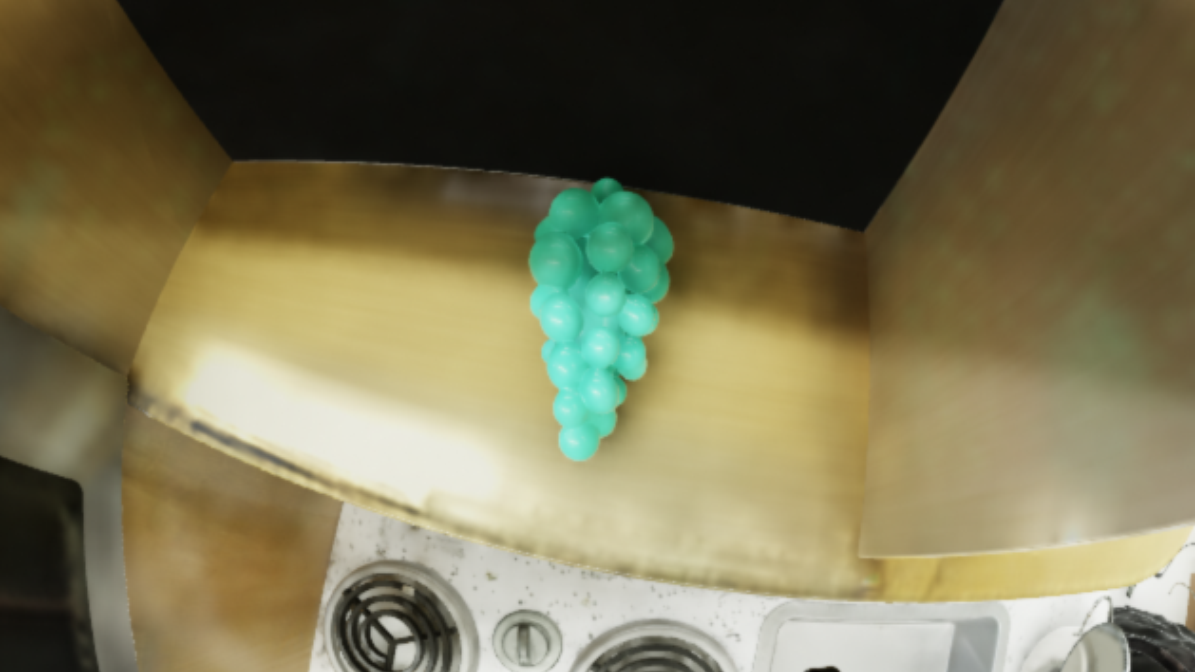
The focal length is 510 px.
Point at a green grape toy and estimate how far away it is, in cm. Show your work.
Pixel: (601, 259)
Edges: (532, 311), (655, 328)
Size in pixels = √((655 − 532)² + (328 − 311)²) = 124 px
Actual size ≈ 3.3 cm
Depth = focal length × actual size ÷ size in pixels = 510 × 3.3 ÷ 124 = 13.6 cm
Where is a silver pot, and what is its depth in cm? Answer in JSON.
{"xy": [1087, 669], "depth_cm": 27.5}
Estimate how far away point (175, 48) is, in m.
0.131
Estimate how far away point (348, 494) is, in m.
0.142
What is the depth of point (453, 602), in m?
0.333
